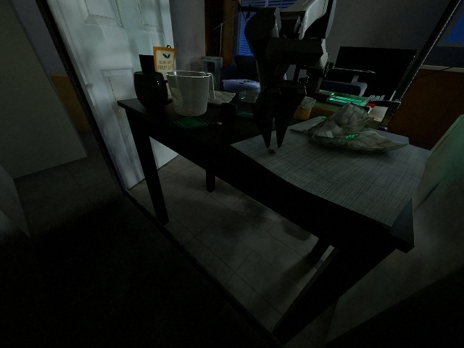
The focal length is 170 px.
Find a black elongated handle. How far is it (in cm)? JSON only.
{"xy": [149, 66], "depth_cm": 52.8}
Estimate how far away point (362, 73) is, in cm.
90.4
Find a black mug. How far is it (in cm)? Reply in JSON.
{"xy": [154, 90], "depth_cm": 56.4}
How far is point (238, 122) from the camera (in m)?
0.558
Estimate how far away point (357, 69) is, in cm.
106.4
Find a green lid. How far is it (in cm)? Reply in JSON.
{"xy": [191, 125], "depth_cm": 49.8}
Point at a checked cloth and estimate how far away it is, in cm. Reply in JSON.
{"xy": [364, 141], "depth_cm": 43.4}
